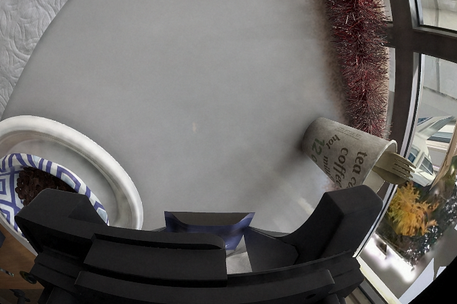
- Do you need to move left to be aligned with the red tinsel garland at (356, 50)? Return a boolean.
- False
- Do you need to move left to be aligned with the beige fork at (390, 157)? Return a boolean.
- False
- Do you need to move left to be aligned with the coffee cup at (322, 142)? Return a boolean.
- False
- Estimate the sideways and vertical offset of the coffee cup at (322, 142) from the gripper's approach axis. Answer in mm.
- Go 143 mm to the right and 38 mm up.
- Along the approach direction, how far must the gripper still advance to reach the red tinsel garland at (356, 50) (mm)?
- That'd be 107 mm.
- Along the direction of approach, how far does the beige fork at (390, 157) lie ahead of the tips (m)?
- The beige fork at (390, 157): 0.030 m.
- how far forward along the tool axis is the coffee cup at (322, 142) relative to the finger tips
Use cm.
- Roughly 8.7 cm ahead of the tips.
